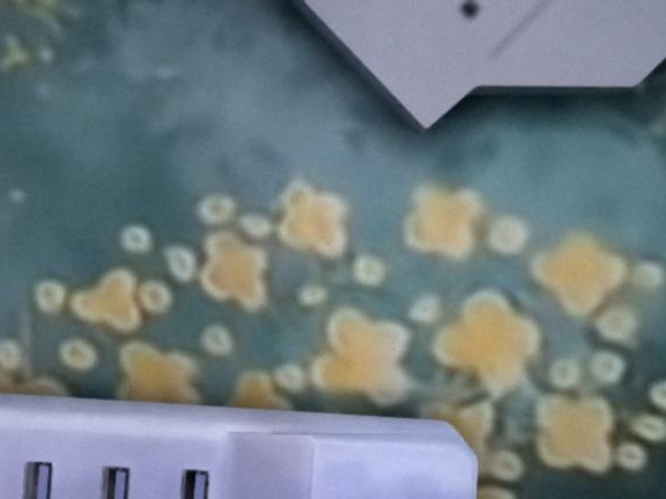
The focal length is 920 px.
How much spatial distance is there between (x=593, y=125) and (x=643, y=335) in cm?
5.0

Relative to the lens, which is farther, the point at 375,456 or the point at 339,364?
the point at 339,364

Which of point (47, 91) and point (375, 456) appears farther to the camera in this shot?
point (47, 91)

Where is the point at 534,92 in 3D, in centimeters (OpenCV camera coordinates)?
(4.6, -3.5, 20.9)

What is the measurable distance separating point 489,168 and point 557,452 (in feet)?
0.223

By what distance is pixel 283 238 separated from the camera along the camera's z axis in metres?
0.211

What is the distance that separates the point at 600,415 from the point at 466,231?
0.175 feet

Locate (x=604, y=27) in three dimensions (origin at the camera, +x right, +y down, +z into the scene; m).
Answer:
(0.059, -0.048, 0.200)

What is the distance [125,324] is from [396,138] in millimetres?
75

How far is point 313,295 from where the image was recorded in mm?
212

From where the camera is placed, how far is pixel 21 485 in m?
0.189

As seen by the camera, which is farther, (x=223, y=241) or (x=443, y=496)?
(x=223, y=241)

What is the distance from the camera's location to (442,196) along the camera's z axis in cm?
21.3

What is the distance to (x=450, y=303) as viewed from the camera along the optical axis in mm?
214

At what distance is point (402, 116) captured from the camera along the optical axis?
0.679 ft

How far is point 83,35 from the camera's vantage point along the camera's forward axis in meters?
0.208

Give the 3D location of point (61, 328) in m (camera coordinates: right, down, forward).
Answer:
(-0.062, 0.018, 0.209)

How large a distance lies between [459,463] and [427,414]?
29mm

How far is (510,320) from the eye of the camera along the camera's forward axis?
0.214 meters

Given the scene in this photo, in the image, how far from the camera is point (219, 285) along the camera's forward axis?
0.692ft

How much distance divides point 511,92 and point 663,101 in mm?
37
